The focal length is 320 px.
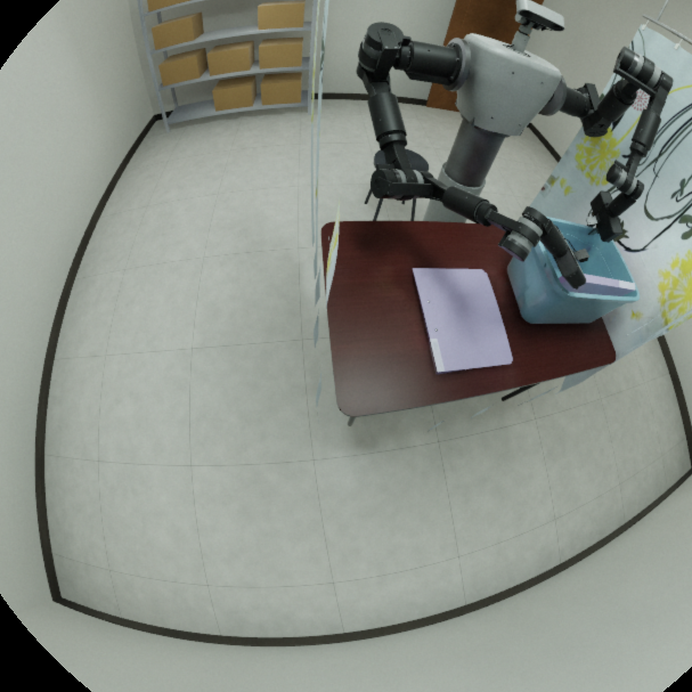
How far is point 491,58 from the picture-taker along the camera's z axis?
1.675ft

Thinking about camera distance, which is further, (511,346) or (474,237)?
(474,237)

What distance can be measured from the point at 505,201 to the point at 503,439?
190.5 cm

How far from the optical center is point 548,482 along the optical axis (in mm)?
1360

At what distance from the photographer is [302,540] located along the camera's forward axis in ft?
4.055

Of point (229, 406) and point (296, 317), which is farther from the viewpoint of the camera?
point (296, 317)

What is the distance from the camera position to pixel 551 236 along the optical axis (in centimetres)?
52.1

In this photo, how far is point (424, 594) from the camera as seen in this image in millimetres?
1143

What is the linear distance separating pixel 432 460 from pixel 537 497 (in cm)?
65.3

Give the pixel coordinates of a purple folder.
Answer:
(470, 304)

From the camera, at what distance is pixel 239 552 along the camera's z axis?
119.0 cm

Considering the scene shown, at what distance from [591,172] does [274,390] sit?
169.0 cm

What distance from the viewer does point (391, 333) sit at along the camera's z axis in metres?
0.829

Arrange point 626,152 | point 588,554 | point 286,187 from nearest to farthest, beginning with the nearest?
point 626,152 → point 588,554 → point 286,187

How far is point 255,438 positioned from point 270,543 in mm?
499

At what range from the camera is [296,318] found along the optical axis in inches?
65.04

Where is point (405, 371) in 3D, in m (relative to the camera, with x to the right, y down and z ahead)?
(0.150, 0.064, 0.790)

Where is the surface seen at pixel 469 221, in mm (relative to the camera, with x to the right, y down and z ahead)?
(875, -895, 2031)
